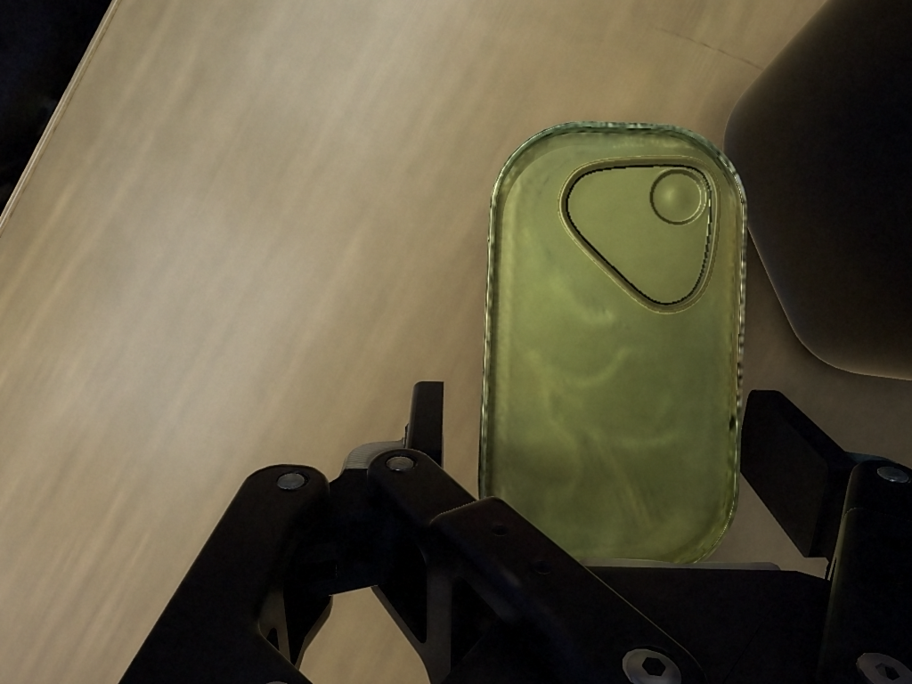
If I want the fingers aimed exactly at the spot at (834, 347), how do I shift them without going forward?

The move is 8.0 cm right and 0.5 cm up.

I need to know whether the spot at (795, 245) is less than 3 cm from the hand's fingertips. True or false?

false

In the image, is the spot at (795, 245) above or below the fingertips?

The spot at (795, 245) appears above the fingertips in the image.

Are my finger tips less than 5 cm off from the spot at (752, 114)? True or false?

false

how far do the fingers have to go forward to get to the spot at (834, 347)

3.1 cm from the fingertips.

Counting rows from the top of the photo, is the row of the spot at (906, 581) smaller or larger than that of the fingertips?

The row number is larger for the spot at (906, 581).

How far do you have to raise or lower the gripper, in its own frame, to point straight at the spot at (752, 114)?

The gripper's vertical error to the spot at (752, 114), expressed in its own frame, is 7.1 cm up.

